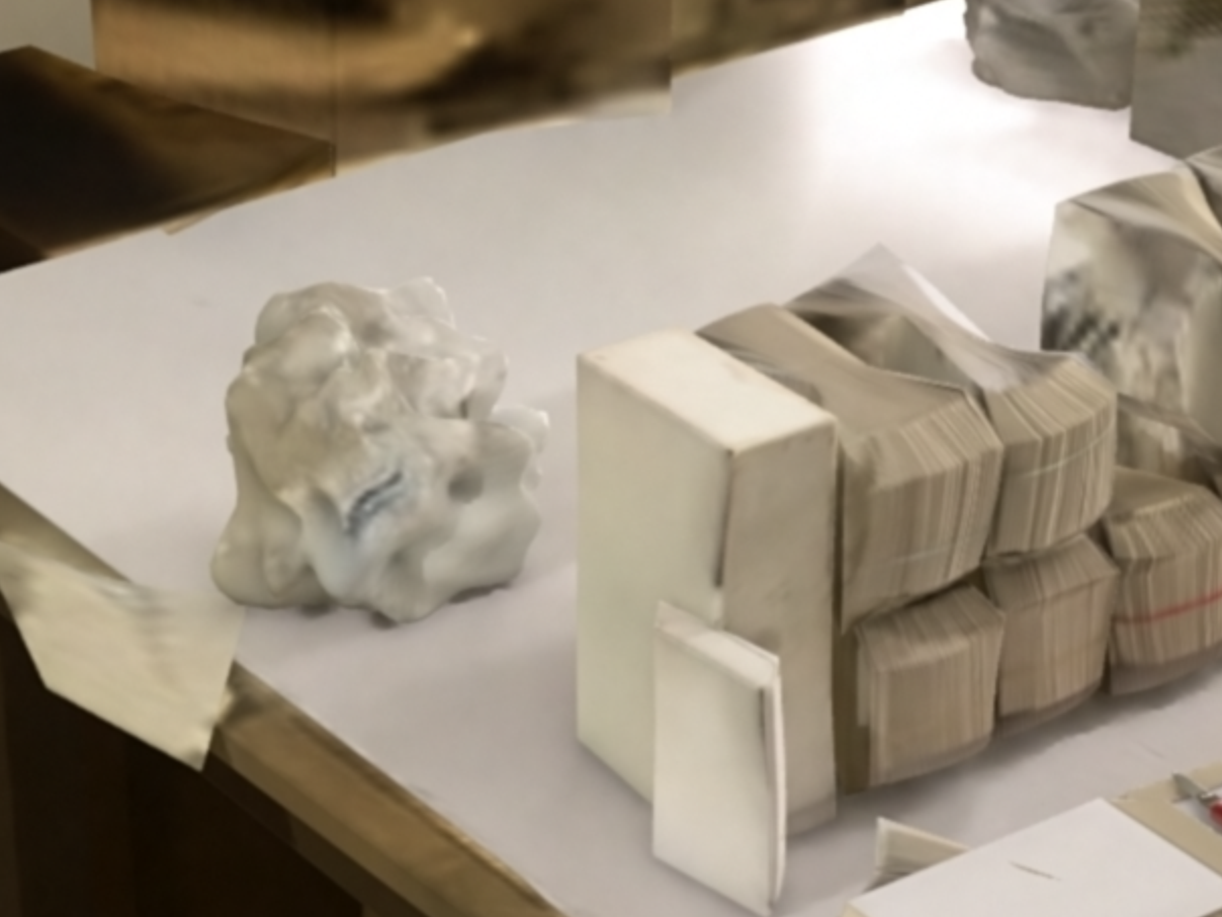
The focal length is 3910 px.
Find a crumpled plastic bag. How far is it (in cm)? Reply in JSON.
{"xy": [359, 389], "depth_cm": 218.9}
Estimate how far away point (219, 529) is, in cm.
234.7
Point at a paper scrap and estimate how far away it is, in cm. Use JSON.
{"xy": [164, 687], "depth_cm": 218.2}
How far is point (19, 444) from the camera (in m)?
2.452
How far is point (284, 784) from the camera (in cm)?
210.6
